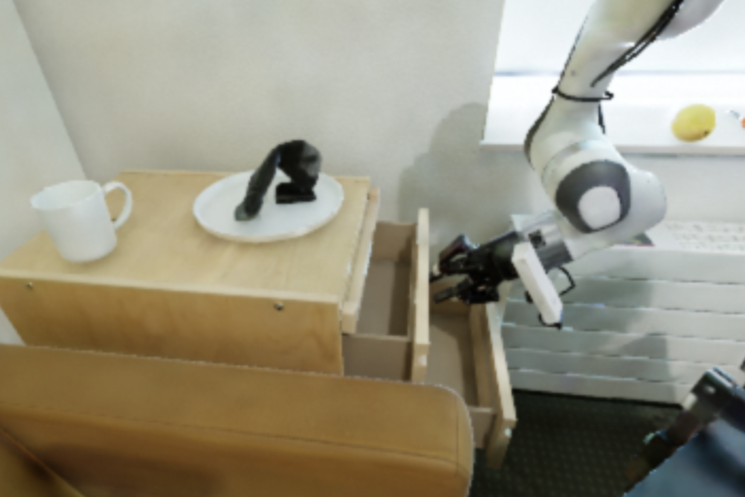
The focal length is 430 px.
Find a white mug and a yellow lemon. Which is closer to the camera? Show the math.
White mug: pixel (77, 207), depth: about 59.7 cm
Yellow lemon: pixel (701, 124), depth: about 78.2 cm
Comparison: 59.7 < 78.2
Closer: white mug
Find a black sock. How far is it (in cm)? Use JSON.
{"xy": [308, 164], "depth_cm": 74.3}
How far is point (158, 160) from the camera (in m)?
1.035
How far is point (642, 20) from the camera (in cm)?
41.6
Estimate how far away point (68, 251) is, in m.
0.632
